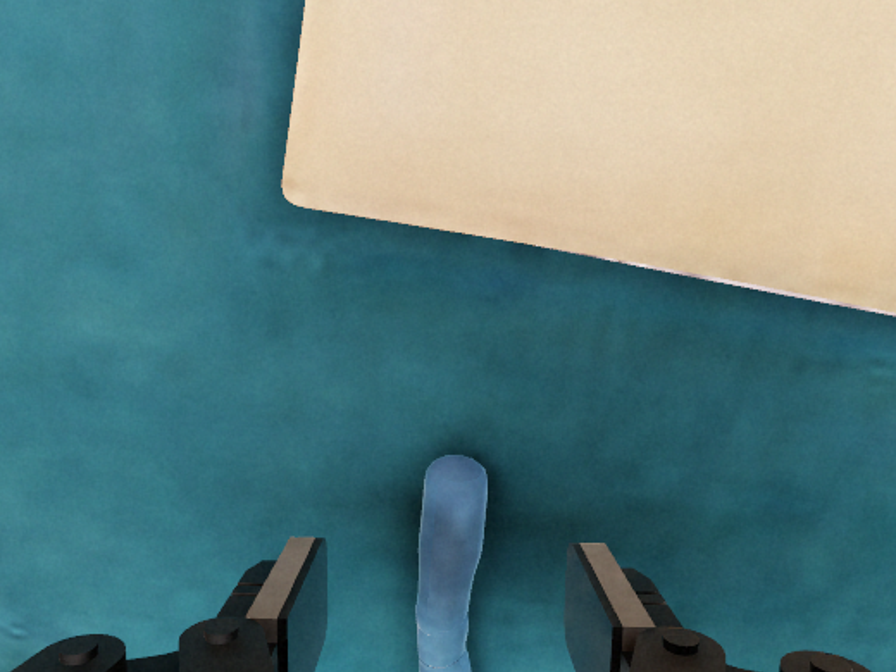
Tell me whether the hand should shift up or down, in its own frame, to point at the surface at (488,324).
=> In the gripper's frame, pointing straight at the surface at (488,324) requires the gripper to move up.
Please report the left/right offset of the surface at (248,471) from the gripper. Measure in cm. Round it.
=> The side offset from the fingertips to the surface at (248,471) works out to 5 centimeters to the left.
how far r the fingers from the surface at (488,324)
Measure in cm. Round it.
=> Right now, the surface at (488,324) is 6 centimeters from the gripper tips.
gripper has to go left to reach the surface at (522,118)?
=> no
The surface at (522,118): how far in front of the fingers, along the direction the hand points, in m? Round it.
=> The remaining forward travel before the fingers are even with the surface at (522,118) is 0.02 meters.
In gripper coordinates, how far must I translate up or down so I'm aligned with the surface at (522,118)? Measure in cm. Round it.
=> The up/down move of the end effector in its own frame that lines it up with the surface at (522,118) is 9 centimeters up.
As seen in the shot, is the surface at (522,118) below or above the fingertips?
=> The surface at (522,118) appears above the fingertips in the shot.
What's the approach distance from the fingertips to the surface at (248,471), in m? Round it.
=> Moving straight along its axis, the tool tip reaches the level of the surface at (248,471) after 0.05 meters.
